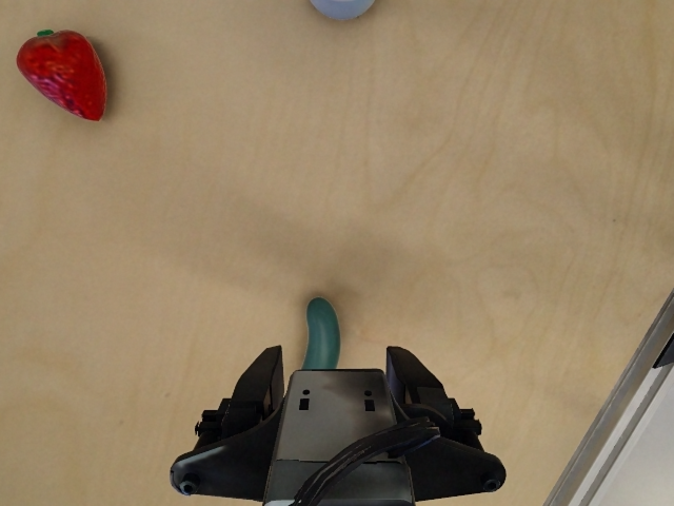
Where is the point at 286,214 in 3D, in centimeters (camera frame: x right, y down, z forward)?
(-3.3, -2.5, 26.1)

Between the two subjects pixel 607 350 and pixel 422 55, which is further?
pixel 607 350

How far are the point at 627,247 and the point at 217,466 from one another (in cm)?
27.8

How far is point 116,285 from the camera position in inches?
10.59

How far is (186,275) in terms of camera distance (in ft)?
0.88

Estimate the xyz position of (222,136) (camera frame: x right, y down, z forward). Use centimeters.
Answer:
(-7.3, -7.4, 25.4)

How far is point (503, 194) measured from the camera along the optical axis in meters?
0.26

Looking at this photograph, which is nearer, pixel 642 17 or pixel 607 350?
pixel 642 17

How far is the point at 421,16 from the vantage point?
24.3cm

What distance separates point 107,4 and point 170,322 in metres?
0.20

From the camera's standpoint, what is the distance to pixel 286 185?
258mm

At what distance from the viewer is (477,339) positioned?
27.4 cm

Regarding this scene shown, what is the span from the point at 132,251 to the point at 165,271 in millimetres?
26

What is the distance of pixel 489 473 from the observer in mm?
120

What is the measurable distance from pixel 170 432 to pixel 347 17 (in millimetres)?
301

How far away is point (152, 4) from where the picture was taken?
0.795 feet

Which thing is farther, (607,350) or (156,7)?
(607,350)
